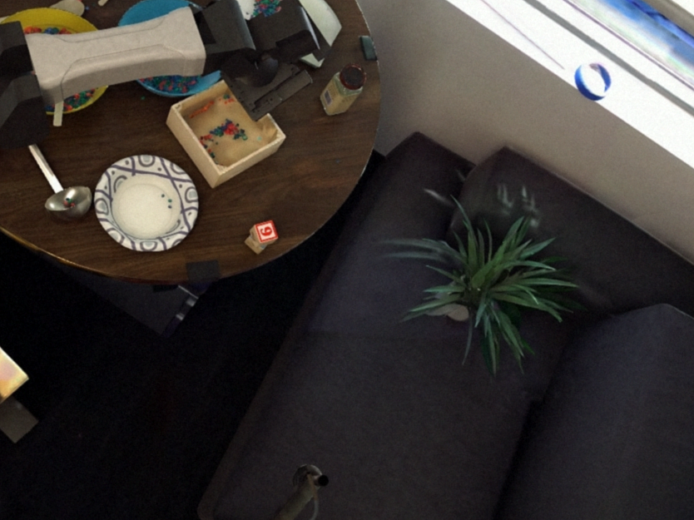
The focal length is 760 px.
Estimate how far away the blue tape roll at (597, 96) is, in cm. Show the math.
True span: about 9.5 cm
Edge pixels: (580, 65), (609, 94)
Apparent span = sqrt((609 - 580)^2 + (94 - 65)^2) = 41 px
Depth = focal length * true span / apparent span = 760 * 9.5 / 41 = 176.1 cm
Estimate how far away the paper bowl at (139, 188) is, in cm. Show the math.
True span: about 14.9 cm
Edge pixels: (94, 203), (197, 203)
Apparent span = 197 - 94 = 103 px
Depth = focal length * true span / apparent span = 760 * 14.9 / 103 = 109.9 cm
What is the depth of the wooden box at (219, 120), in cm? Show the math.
True span: about 14.2 cm
Edge pixels: (199, 92), (251, 166)
Apparent span = sqrt((251 - 199)^2 + (166 - 92)^2) = 90 px
Depth = focal length * true span / apparent span = 760 * 14.2 / 90 = 119.9 cm
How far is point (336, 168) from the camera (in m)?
1.310
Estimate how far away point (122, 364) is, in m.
2.082
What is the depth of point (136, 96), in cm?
122.6
